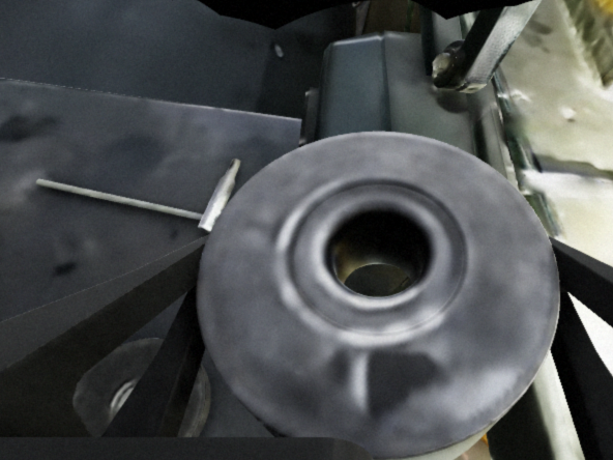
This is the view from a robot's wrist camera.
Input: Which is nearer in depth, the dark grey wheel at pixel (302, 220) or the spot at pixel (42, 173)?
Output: Looks like the dark grey wheel at pixel (302, 220).
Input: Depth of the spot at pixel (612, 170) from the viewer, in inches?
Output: It's 11.1 inches away.
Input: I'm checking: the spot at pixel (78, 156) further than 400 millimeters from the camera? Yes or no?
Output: yes
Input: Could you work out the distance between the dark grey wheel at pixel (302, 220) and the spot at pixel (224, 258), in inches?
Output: They're about 0.9 inches apart.
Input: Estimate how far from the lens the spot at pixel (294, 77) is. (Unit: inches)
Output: Around 51.6 inches.
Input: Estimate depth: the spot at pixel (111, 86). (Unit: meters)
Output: 1.233 meters or so.
